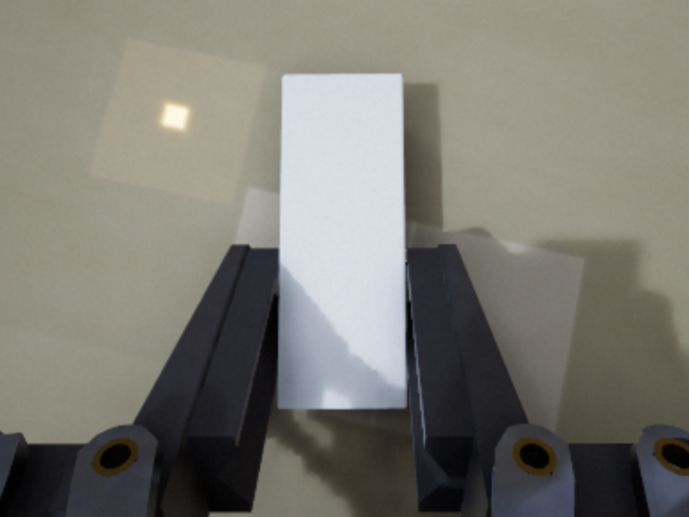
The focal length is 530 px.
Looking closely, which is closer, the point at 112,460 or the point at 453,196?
the point at 112,460

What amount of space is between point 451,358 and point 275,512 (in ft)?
0.265

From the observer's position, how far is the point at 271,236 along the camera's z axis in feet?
0.509

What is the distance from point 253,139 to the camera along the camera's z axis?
15.9 centimetres

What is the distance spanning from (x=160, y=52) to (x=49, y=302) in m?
0.081

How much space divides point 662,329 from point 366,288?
8.8cm

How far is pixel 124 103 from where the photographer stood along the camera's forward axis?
16.3 cm

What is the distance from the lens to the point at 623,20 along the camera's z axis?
0.157 meters

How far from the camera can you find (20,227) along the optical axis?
0.160 meters

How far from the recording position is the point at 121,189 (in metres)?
0.160

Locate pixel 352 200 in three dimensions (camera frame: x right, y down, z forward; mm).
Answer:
(2, -14, 125)

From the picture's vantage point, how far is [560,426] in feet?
0.472

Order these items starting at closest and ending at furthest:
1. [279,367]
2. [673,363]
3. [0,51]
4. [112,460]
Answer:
[112,460]
[279,367]
[673,363]
[0,51]

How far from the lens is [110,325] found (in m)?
0.155

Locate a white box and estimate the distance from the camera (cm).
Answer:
(338, 236), 12.5 cm

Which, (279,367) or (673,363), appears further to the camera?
(673,363)

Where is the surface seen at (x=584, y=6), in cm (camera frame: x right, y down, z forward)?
(7.3, -7.7, 15.8)
